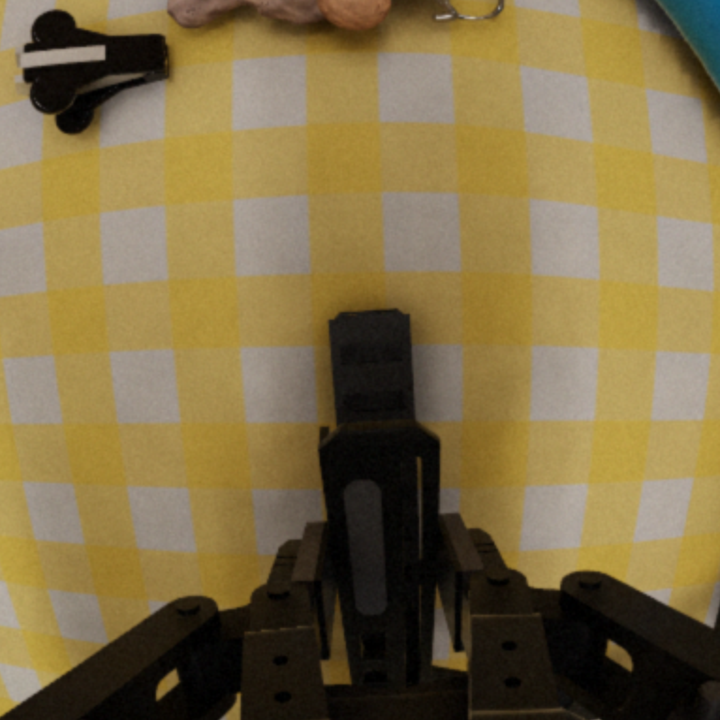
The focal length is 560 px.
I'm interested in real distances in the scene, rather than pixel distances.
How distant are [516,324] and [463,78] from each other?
0.314 feet

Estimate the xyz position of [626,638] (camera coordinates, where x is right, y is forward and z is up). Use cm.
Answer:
(4.8, 8.1, -4.8)

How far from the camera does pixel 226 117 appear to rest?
0.191 meters

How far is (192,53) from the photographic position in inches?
7.35

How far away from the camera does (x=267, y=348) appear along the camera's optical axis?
204 mm

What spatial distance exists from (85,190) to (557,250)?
0.601 ft

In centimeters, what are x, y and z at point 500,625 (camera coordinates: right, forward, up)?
(2.3, 8.0, -4.2)

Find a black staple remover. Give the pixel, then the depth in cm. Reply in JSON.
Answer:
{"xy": [104, 64], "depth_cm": 16.5}

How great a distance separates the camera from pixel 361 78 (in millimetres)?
189

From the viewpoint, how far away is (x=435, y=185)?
195 mm

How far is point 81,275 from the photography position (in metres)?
0.200

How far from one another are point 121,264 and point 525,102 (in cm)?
16.5

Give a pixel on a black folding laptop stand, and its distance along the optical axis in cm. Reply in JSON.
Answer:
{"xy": [384, 626], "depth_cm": 15.6}

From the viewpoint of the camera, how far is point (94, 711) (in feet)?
0.222

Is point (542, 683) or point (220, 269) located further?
point (220, 269)

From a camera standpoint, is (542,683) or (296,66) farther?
(296,66)

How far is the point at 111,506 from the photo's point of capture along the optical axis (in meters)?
0.214

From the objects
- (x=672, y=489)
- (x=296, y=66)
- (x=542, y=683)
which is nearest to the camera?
(x=542, y=683)

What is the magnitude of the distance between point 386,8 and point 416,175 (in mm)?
62
